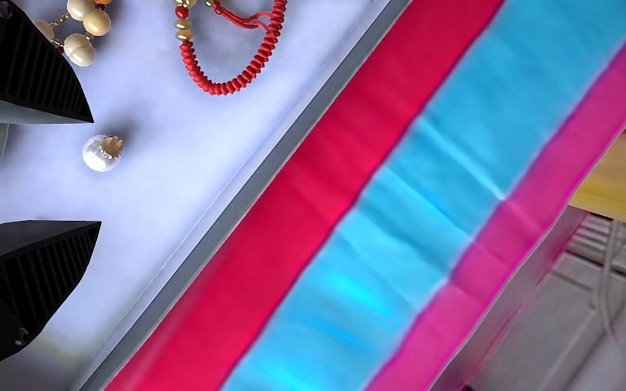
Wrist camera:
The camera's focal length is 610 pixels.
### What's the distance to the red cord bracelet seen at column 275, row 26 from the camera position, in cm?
about 23.0 cm

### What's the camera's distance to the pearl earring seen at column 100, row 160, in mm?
about 231 mm

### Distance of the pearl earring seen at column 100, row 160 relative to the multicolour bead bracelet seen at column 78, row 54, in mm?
about 39 mm

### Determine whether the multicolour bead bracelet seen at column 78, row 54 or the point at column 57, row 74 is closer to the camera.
the point at column 57, row 74

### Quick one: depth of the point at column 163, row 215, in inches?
about 10.1 in

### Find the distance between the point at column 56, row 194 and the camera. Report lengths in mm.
about 242 mm

